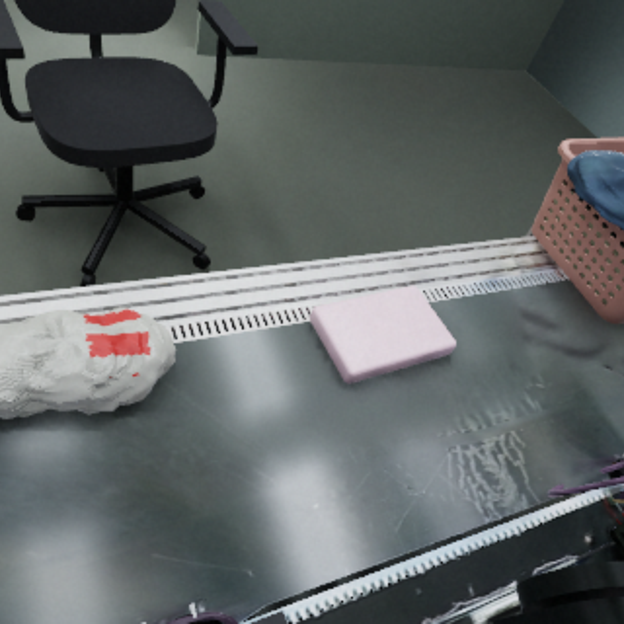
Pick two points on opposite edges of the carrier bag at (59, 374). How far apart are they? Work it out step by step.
Physical span ≈ 11.3 cm
Edge pixels: (56, 310), (61, 411)
Span in the image = √((61 − 56)² + (411 − 310)²) = 101 px
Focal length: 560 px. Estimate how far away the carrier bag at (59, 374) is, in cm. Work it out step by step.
Depth = focal length × physical span ÷ span in the image = 560 × 11.3 ÷ 101 = 62.7 cm
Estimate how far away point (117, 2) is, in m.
1.575
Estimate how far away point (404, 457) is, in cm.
71.0
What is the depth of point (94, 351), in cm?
60.5
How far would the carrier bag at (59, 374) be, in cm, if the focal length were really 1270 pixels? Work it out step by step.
Depth = focal length × physical span ÷ span in the image = 1270 × 11.3 ÷ 101 = 142.1 cm
